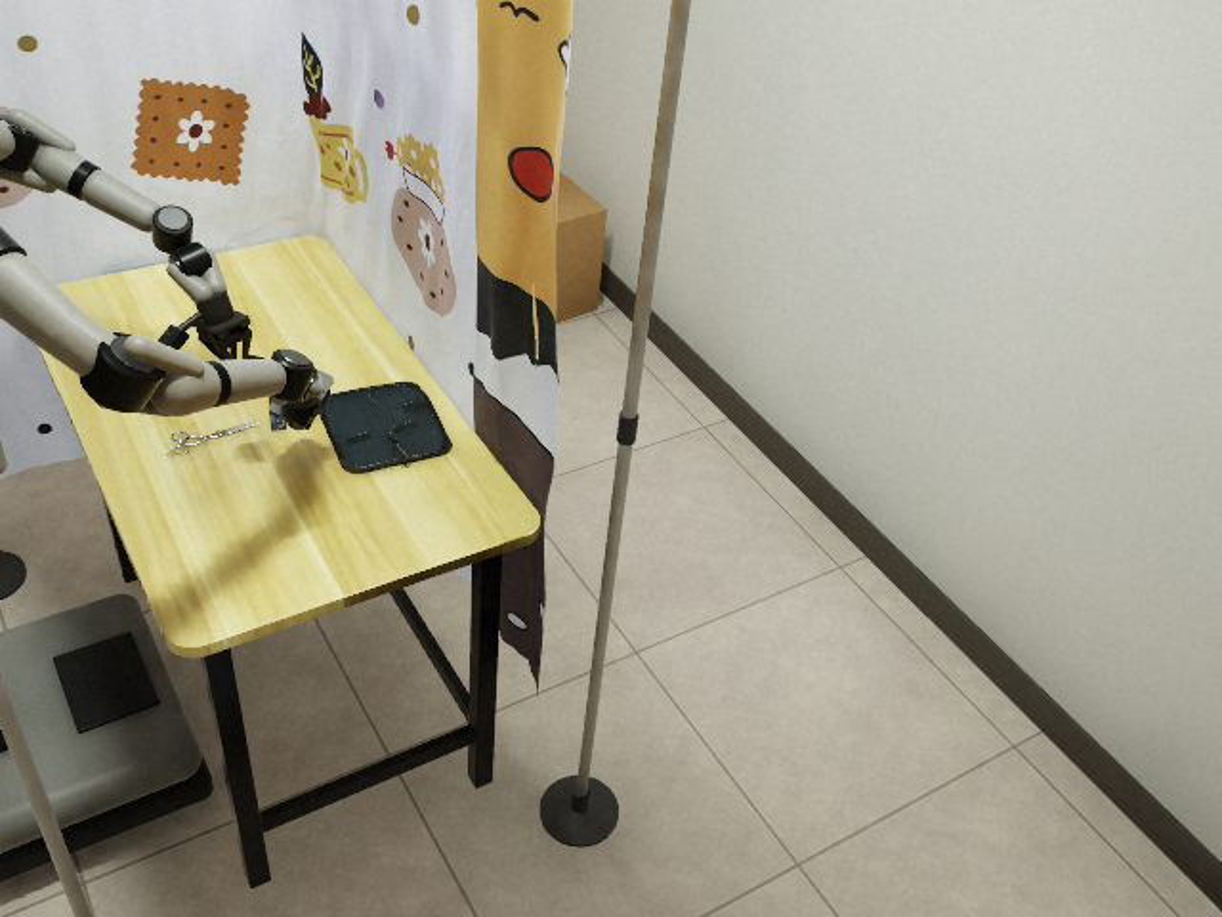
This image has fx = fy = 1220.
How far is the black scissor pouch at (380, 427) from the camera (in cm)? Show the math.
Actual size ≈ 19.1 cm
Endpoints: (328, 436), (438, 418)
Size in the image = √((438 − 328)² + (436 − 418)²) = 111 px
Depth = focal length × actual size / size in the image = 1220 × 19.1 / 111 = 209.9 cm
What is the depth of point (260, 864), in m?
2.215
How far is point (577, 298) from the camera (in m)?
3.698
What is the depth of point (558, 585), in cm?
289.3
